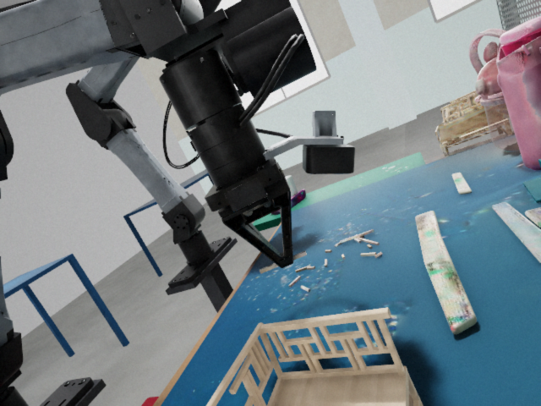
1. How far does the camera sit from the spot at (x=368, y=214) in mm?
~665 millimetres.
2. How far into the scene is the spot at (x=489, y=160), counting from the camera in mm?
~641 millimetres.
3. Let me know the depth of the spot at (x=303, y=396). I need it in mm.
~251 millimetres.
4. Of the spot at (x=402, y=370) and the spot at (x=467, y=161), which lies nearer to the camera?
The spot at (x=402, y=370).
